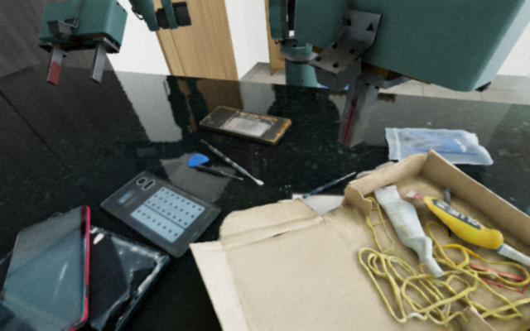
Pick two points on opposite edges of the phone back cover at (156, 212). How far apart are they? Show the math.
True size ≈ 7.9 cm
Edge pixels: (142, 234), (175, 185)
Size in pixels = √((175 − 142)² + (234 − 185)²) = 59 px
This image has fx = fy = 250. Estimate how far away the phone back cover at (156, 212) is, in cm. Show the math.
Distance = focal length × true size / size in pixels = 250 × 7.9 / 59 = 33.5 cm
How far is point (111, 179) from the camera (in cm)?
37.9
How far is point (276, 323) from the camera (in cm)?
18.7
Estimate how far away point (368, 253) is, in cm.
24.8
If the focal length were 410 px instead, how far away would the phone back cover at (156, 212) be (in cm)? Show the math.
Distance = focal length × true size / size in pixels = 410 × 7.9 / 59 = 54.9 cm
